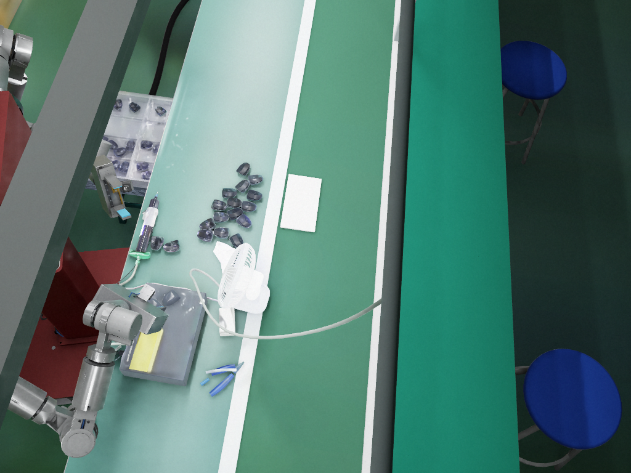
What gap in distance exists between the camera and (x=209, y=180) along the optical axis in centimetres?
176.9

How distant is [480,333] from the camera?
1.62 metres

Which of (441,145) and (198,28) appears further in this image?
(198,28)

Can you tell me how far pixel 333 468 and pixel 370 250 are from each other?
60.6 cm

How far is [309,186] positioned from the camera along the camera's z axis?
1789 mm

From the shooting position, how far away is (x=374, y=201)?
1.79 m

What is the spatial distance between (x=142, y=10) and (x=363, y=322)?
100.0cm

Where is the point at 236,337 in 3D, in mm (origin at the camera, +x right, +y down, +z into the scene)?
(-208, 267, 1556)

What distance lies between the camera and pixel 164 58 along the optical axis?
9.590 ft

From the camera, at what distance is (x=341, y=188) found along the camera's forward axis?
1.81m

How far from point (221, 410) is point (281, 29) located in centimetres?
132.1

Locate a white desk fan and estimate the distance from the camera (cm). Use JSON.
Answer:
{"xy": [257, 294], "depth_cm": 155.1}

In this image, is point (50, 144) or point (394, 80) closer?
point (50, 144)

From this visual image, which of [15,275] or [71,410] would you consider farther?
[71,410]

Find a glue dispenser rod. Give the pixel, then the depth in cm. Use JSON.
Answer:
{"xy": [143, 236], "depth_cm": 163.4}

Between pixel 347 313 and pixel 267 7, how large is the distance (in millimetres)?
1185

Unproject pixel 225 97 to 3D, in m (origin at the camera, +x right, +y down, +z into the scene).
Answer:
(-0.295, -0.456, 1.919)

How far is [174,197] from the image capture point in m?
1.73

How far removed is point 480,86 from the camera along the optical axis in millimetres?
2045
